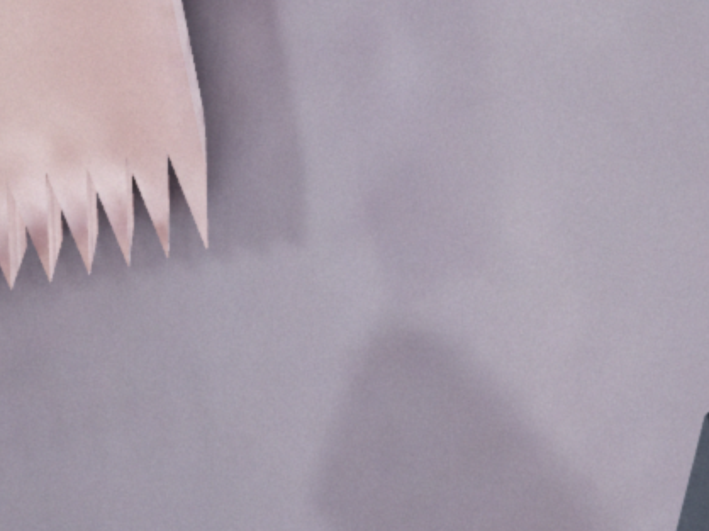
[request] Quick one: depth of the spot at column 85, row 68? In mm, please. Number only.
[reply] 161
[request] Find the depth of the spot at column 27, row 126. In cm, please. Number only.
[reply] 16.2
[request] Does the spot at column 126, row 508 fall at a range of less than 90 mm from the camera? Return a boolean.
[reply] false
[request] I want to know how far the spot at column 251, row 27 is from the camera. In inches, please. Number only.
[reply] 7.1
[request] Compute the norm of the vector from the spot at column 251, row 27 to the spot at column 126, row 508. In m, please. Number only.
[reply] 0.056
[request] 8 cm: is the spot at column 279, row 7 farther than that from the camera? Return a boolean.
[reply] true
